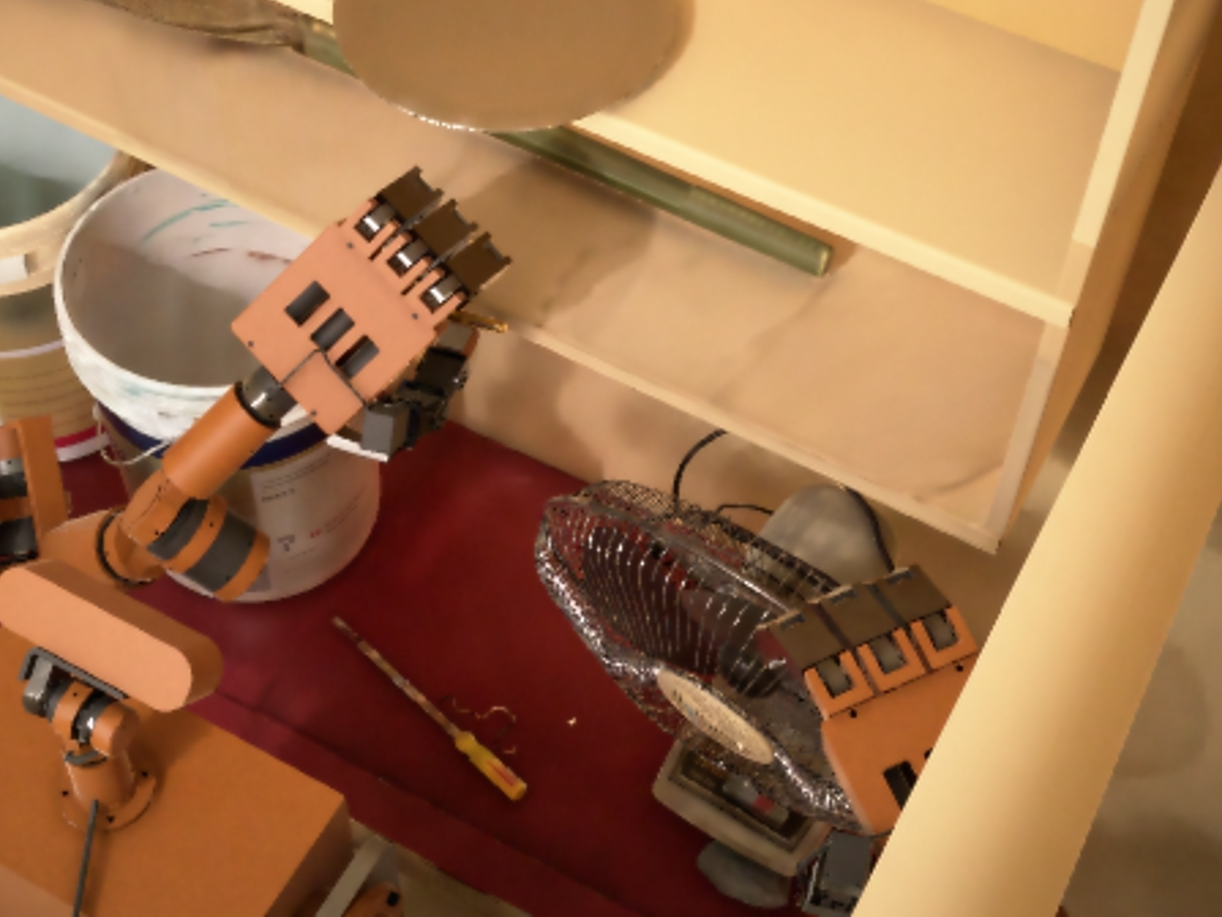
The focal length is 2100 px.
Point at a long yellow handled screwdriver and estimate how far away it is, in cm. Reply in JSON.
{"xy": [475, 749], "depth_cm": 211.6}
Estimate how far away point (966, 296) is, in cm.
177.9
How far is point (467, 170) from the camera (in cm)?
187.2
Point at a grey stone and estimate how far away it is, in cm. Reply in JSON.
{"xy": [748, 885], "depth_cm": 202.0}
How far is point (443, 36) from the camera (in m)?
1.571
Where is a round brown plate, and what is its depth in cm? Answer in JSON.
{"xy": [527, 36], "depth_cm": 157.1}
